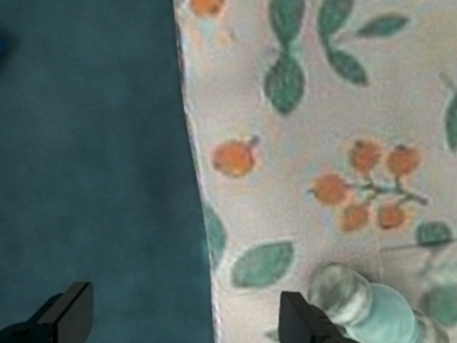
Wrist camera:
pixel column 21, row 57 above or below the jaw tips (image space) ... above
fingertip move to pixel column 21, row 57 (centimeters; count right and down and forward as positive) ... [-10, -12, +8]
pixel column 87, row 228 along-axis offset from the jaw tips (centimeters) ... 8
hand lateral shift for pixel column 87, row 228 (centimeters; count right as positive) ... -7
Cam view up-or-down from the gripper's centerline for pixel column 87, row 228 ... up
